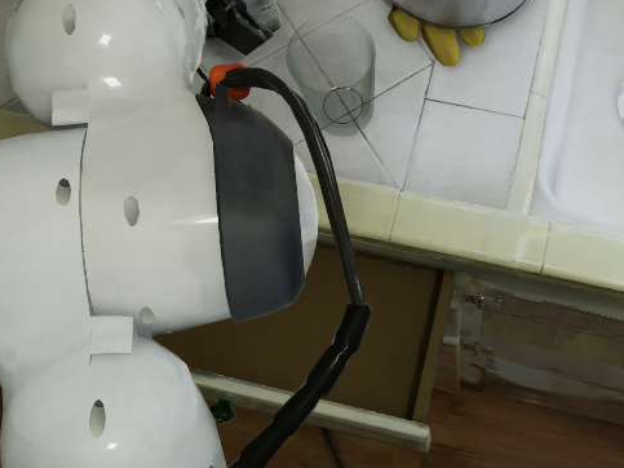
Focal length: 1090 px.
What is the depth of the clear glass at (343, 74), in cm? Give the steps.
Real size ≈ 8.1 cm
Opposite edges: (290, 74), (374, 74)
Size in pixels = 374 - 290 = 84 px
Depth = focal length · real size / size in pixels = 1090 · 8.1 / 84 = 105.1 cm
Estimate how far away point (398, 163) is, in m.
1.152
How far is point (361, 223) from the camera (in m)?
1.120
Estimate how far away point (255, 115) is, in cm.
56.0
